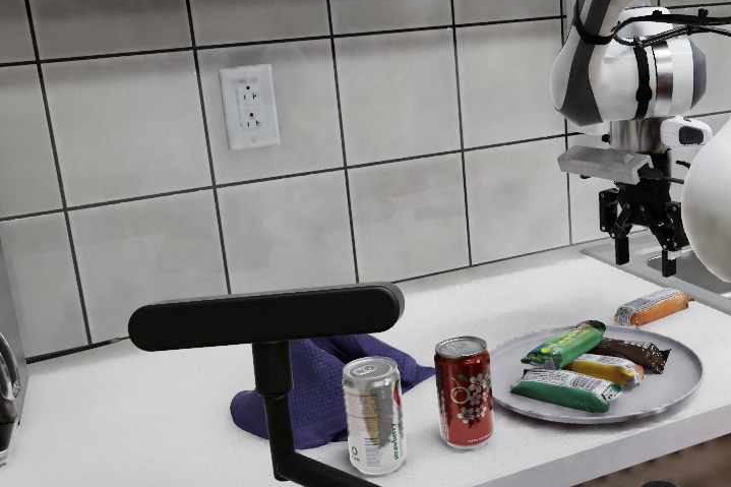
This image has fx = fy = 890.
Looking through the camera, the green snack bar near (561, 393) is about 39 inches away.
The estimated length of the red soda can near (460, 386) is 4 inches.
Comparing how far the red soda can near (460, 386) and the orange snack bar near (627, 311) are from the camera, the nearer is the red soda can.
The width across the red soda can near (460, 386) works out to 2 inches.
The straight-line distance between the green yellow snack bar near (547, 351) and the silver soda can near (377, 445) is 10 inches.
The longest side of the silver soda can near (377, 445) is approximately 4 inches.
